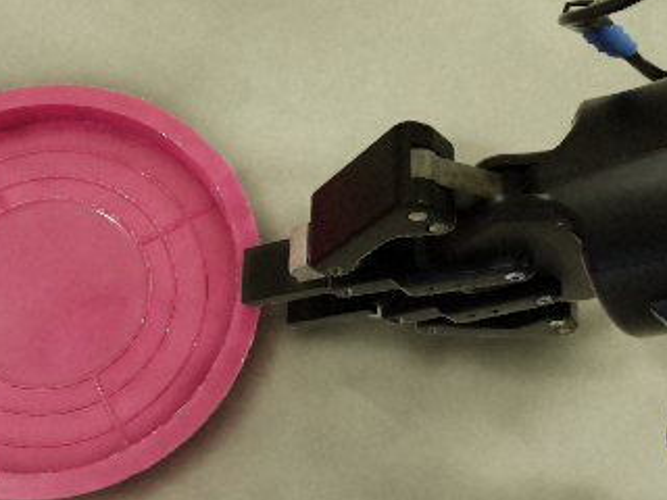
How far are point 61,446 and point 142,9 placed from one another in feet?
0.670

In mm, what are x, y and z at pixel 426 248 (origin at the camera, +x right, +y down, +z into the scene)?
(29, 0, 312)

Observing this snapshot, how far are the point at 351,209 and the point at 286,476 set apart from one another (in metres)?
0.123

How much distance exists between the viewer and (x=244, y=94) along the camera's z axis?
427 millimetres

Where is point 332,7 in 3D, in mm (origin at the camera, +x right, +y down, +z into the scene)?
(-1, -110, 448)

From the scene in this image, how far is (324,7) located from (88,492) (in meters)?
0.240

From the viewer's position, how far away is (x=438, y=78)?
0.436m

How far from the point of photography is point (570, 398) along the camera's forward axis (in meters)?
0.382

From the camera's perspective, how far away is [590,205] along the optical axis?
27.3 cm

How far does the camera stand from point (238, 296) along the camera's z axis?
372 mm

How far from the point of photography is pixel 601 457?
374 millimetres

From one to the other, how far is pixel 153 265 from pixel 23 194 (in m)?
0.065

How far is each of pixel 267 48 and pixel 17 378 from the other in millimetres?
183

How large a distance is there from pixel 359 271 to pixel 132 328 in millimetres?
109

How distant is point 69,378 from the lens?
37.1cm

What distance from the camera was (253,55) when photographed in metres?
0.436

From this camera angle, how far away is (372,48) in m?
0.440

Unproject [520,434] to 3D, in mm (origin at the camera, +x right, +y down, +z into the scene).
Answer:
(71, 71, 375)
